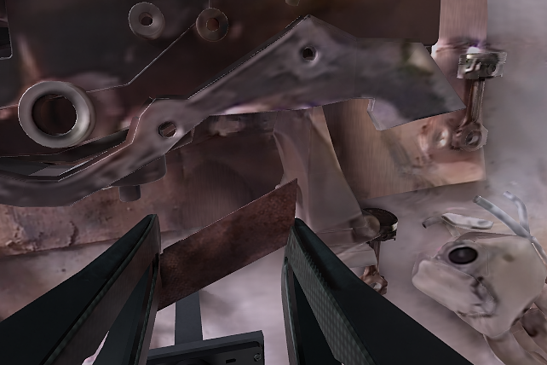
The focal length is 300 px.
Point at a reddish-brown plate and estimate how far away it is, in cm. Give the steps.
Pixel: (184, 278)
Edge pixels: (161, 281), (295, 209)
Apparent size = √((295 − 161)² + (281 − 209)²) = 152 px
Physical size ≈ 4.8 cm
Distance from the camera = focal length × physical size / apparent size = 300 × 4.8 / 152 = 9.5 cm
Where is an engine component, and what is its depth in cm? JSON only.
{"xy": [469, 275], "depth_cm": 50.1}
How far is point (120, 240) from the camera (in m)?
0.079
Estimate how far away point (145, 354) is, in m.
0.083
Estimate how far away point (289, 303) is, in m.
0.087
